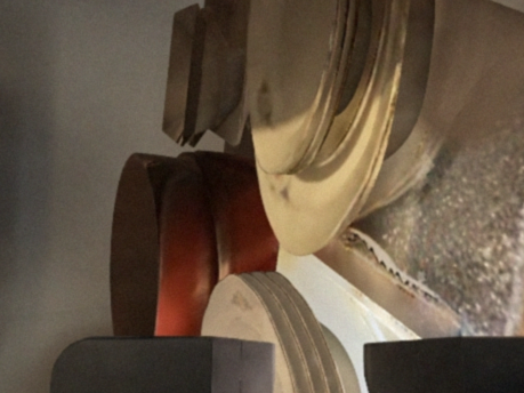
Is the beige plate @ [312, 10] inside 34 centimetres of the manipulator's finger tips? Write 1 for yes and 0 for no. 1
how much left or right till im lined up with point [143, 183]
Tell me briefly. 20.8 centimetres to the left, approximately.
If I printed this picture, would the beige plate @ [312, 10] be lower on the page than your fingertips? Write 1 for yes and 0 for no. 0.
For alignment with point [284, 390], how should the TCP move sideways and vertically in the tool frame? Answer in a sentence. The move is 1.5 centimetres to the left and 5.4 centimetres down.
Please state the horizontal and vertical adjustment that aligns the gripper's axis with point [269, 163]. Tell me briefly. 2.9 centimetres to the left and 8.0 centimetres up, roughly.
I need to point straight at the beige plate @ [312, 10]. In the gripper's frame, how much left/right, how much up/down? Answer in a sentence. The alignment correction needed for the beige plate @ [312, 10] in gripper coordinates is 0.2 centimetres to the right and 19.0 centimetres up.
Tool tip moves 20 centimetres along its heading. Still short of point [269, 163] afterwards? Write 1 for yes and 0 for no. 0
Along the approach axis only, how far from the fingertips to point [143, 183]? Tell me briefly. Around 36.1 centimetres forward.
